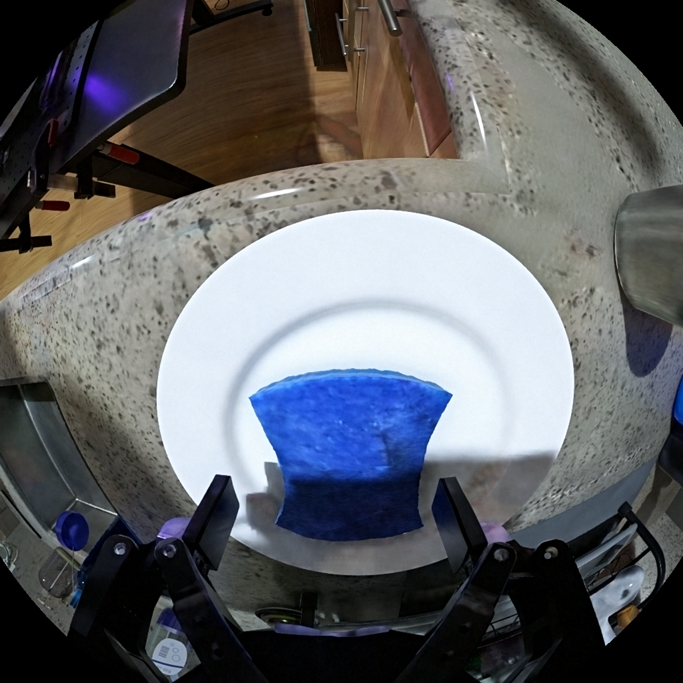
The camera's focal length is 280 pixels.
Q1. How long would a straight line from the surface at 331,371 to the blue sponge near 366,442 be? Roughly is fine.
A1. 3 centimeters.

Q2. How long would a straight line from the surface at 397,473 to the surface at 172,455 be? Roughly is fine.
A2. 12 centimeters.

Q3. How long would a straight line from the surface at 354,315 to the surface at 370,212 be? Roughly is fine.
A3. 4 centimeters.

Q4. How long would a straight line from the surface at 201,558 to the surface at 375,129 be? Roughly is fine.
A4. 67 centimeters.

